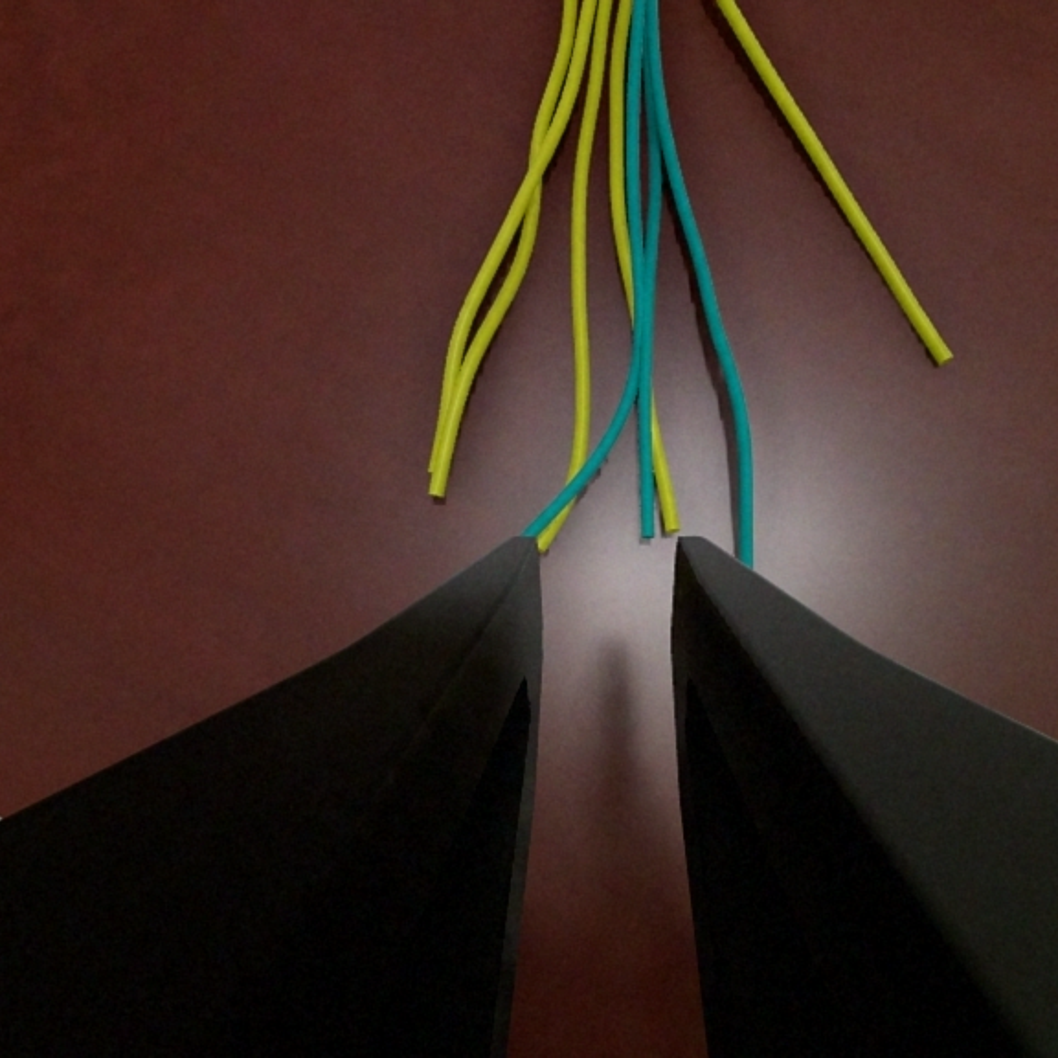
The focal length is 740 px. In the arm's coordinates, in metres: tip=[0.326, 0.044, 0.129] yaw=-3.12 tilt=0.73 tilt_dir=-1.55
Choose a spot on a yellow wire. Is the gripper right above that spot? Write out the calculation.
Yellow wire: at (614, 105)
Where the gripper would land: (606, 614)
Offset right in the image ≈ 0.002 m
Offset up in the image ≈ 0.096 m
Image right, in the arm's axes = (cos(yaw), sin(yaw)) = (cos(-3.12), sin(-3.12)) = (-1.000, -0.022)
Image up, in the arm's axes = (-sin(yaw), cos(yaw)) = (0.022, -1.000)
Move = offset right · image right + offset up · image up = 0.002 · (-1.000, -0.022) + 0.096 · (0.022, -1.000) = (0.000, -0.096) m
Target = tip + move = (0.326, 0.044) + (0.000, -0.096) = (0.326, -0.052) m
Length of the move = √(0.000² + (-0.096)²) = 0.096 m
Lined up (within 0.02 m)? 0.096 ≥ 0.02, so no
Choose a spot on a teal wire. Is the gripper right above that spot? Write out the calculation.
Teal wire: at (748, 540)
Where the gripper would land: (606, 614)
Offset right in the image ≈ 0.024 m
Offset up in the image ≈ 0.012 m
Image right, in the arm's axes = (cos(yaw), sin(yaw)) = (cos(-3.12), sin(-3.12)) = (-1.000, -0.022)
Image up, in the arm's axes = (-sin(yaw), cos(yaw)) = (0.022, -1.000)
Move = offset right · image right + offset up · image up = 0.024 · (-1.000, -0.022) + 0.012 · (0.022, -1.000) = (-0.024, -0.013) m
Target = tip + move = (0.326, 0.044) + (-0.024, -0.013) = (0.302, 0.031) m
Length of the move = √((-0.024)² + (-0.013)²) = 0.027 m
Lined up (within 0.02 m)? 0.027 ≥ 0.02, so no
